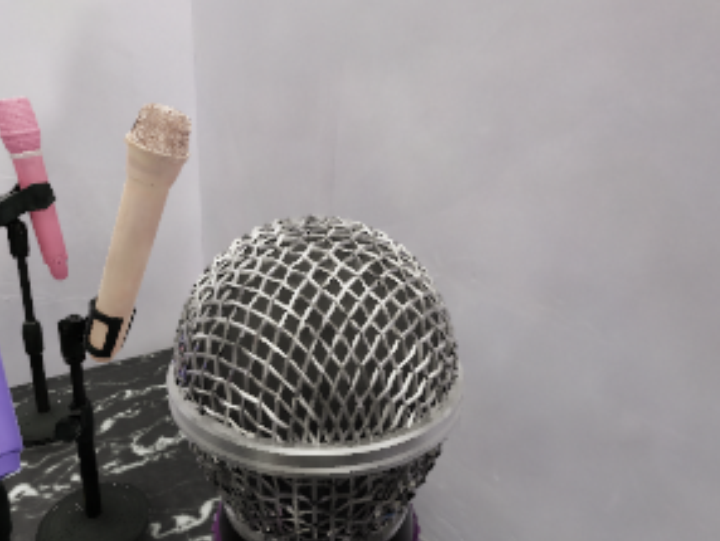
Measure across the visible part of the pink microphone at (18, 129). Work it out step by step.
True size ≈ 10.3 cm
Opposite edges: (12, 98), (29, 185)
Apparent size = sqrt((29 - 12)^2 + (185 - 98)^2) = 89 px
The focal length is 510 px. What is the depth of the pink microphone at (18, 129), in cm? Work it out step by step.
Distance = focal length * true size / apparent size = 510 * 10.3 / 89 = 59.0 cm
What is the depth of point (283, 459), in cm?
6.8
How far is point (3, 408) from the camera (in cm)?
30.8
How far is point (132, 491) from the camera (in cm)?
56.9
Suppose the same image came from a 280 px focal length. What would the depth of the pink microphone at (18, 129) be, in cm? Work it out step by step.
Distance = focal length * true size / apparent size = 280 * 10.3 / 89 = 32.4 cm
